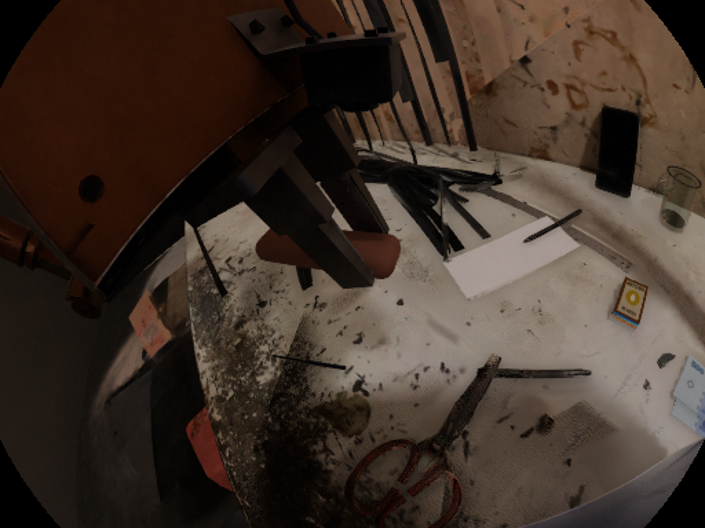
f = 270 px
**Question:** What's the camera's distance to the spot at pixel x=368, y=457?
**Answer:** approx. 0.197 meters

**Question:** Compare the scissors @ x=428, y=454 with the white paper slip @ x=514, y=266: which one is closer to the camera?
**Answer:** the scissors

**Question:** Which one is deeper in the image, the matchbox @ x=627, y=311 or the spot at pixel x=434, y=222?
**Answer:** the spot at pixel x=434, y=222

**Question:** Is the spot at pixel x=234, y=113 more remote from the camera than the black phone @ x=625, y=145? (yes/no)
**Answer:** no

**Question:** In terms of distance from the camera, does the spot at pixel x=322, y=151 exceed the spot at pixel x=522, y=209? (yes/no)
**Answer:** no

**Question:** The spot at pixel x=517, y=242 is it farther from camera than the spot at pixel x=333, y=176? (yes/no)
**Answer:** yes

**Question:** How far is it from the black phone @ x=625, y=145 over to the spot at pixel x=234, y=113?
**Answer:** approx. 0.547 meters

